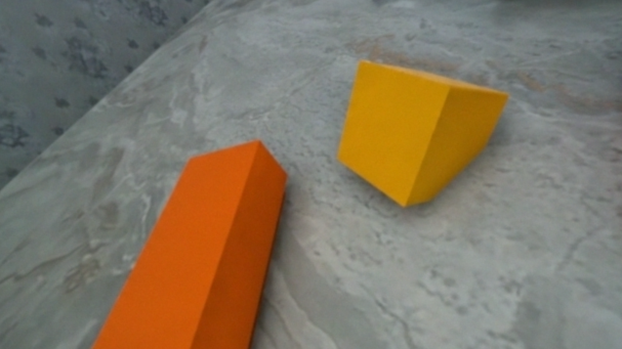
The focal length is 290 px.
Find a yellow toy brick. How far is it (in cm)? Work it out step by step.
Location: (383, 121)
Opposite edges: (345, 121), (477, 155)
Apparent size = sqrt((477 - 345)**2 + (155 - 121)**2) = 136 px
Real size ~ 4.0 cm
Depth = focal length * real size / apparent size = 290 * 4.0 / 136 = 8.5 cm
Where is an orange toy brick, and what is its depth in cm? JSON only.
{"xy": [194, 305], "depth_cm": 6.5}
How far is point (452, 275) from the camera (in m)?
0.070
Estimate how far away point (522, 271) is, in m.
0.065
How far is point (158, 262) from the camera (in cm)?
7.9
